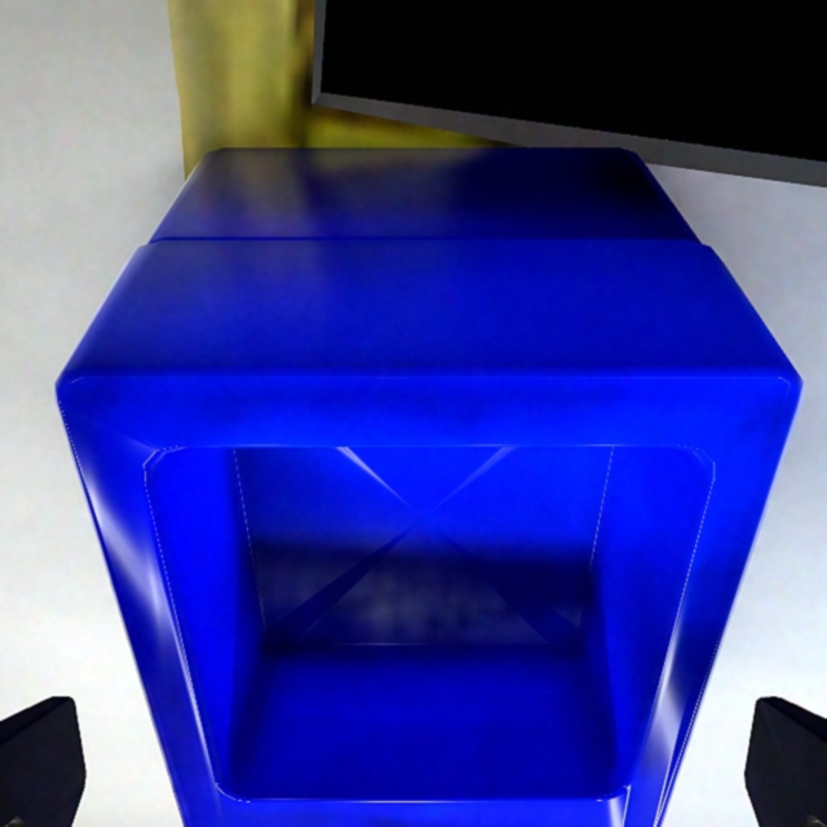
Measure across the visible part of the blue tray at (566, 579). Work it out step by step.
Real size ≈ 7.6 cm
Edges: (94, 533), (759, 533)
Size in pixels = 759 - 94 = 665 px
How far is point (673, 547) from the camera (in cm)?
9.2
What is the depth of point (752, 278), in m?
0.145
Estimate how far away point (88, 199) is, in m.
0.136
